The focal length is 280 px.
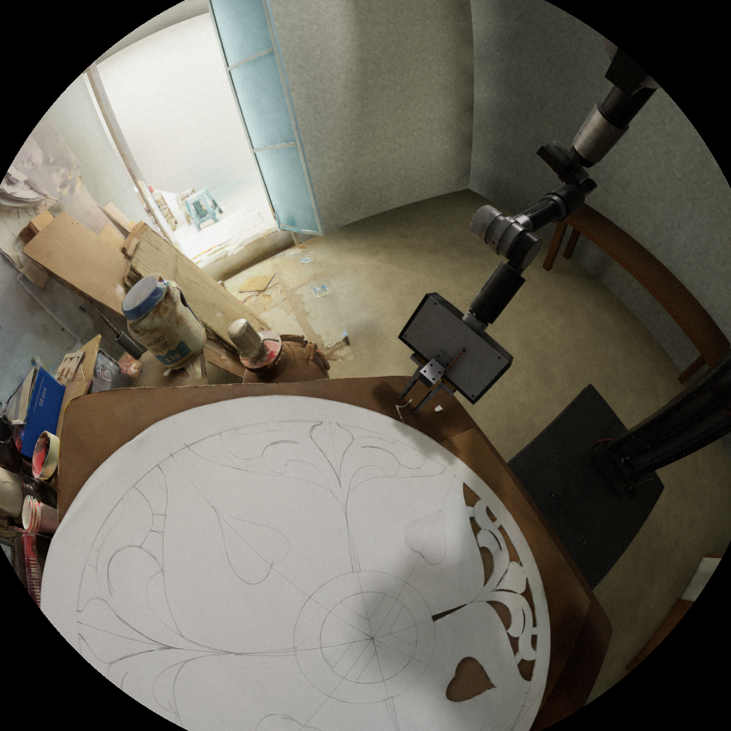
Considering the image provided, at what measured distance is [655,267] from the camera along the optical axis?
907 millimetres

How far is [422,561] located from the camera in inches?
10.39

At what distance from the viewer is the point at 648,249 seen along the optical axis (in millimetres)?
995

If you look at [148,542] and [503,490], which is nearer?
[148,542]

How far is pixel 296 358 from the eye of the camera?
89.1cm

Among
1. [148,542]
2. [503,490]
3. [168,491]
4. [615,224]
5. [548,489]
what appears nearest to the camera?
[148,542]

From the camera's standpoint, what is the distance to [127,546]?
0.463 feet

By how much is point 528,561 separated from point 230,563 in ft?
1.368

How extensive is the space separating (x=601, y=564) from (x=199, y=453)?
98.3 centimetres

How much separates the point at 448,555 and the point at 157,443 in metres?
0.357

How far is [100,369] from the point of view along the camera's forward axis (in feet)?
1.133

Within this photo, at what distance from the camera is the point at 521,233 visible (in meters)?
0.289

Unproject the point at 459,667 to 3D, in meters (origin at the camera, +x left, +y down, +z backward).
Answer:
(-0.104, 0.332, -0.164)

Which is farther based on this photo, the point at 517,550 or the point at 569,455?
the point at 569,455

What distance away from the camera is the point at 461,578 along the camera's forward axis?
0.853 ft

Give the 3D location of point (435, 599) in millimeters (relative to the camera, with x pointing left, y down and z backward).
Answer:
(-78, 261, -229)

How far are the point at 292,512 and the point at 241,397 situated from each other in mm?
153
